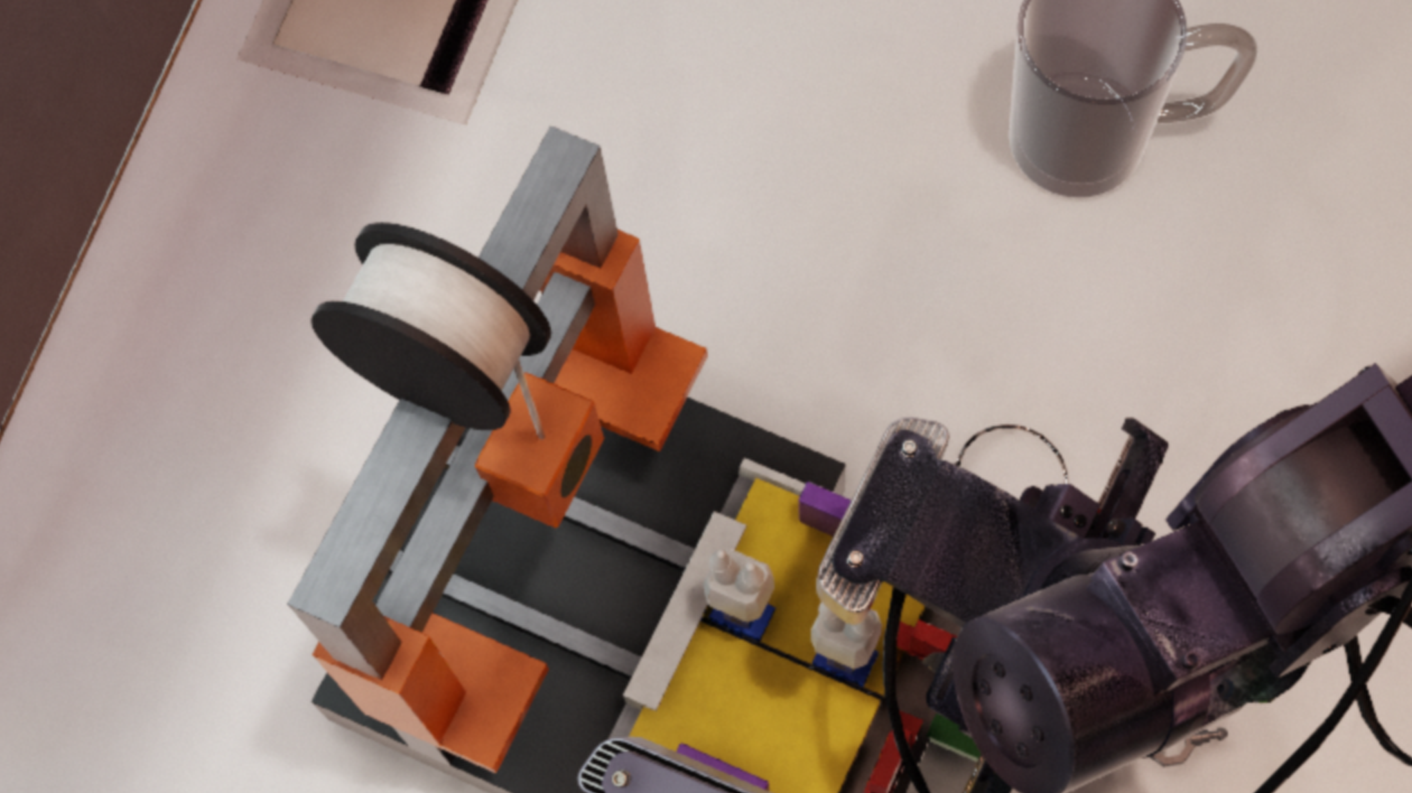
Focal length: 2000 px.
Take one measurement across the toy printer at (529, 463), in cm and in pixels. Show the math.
Physical size: about 23.0 cm
Opposite edges: (343, 727), (649, 294)
Size in pixels = sqrt((649 - 343)^2 + (727 - 294)^2) = 530 px
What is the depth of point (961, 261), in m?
0.958
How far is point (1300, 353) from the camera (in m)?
0.944
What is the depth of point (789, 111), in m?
0.980
